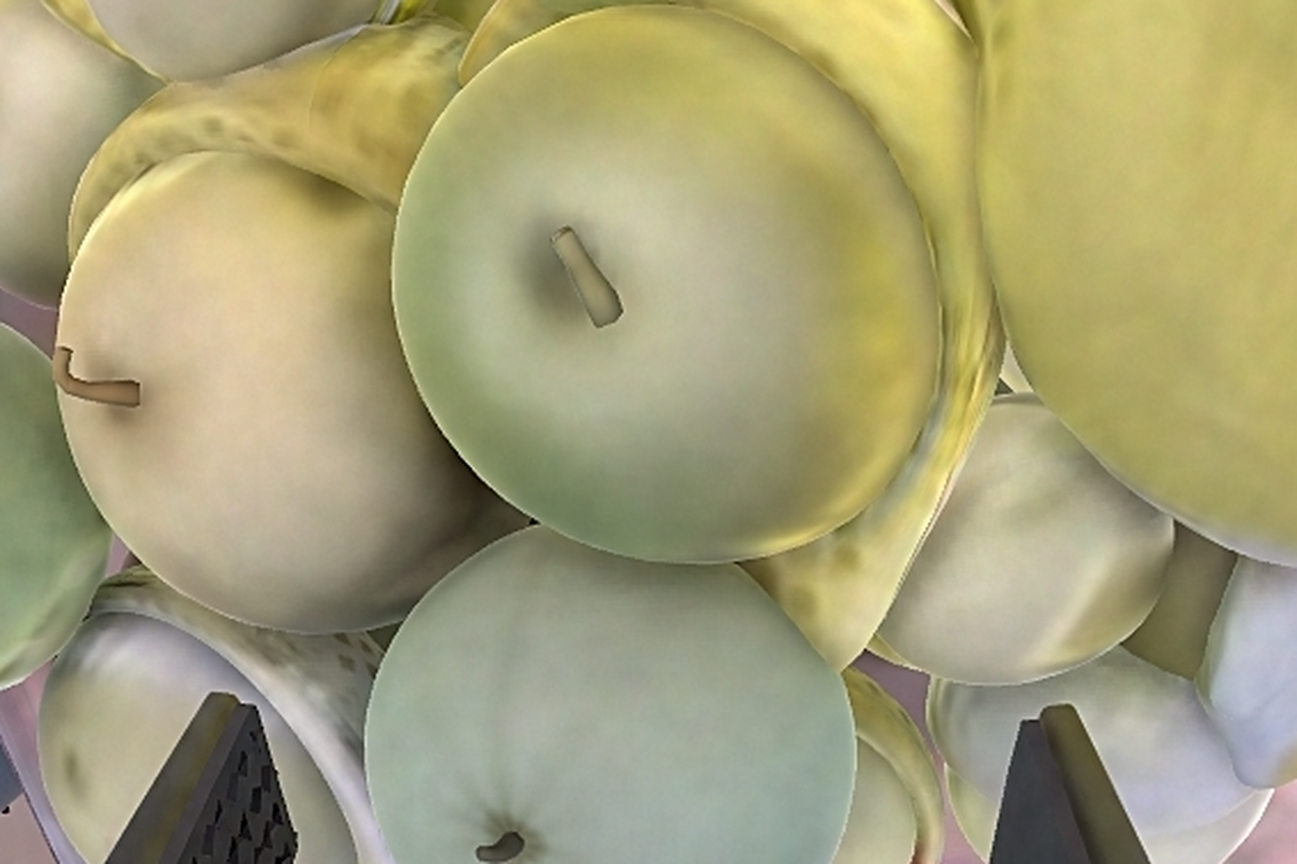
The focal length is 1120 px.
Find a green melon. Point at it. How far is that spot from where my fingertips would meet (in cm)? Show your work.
Where the fingertips would meet: at (635, 802), depth ≈ 11.7 cm
Green melon: at (771, 370), depth ≈ 15.6 cm
Forward = object depth − fingertip depth = 15.6 − 11.7 = 3.9 cm
Right of the fingertips ≈ 1.7 cm
Down from the fingertips ≈ -4.6 cm
Total distance = √(forward² + right² + down²) = √(3.9² + 1.7² + (-4.6)²) = 6.3 cm
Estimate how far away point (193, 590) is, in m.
0.21
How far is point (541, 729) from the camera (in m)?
0.18
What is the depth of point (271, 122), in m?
0.21
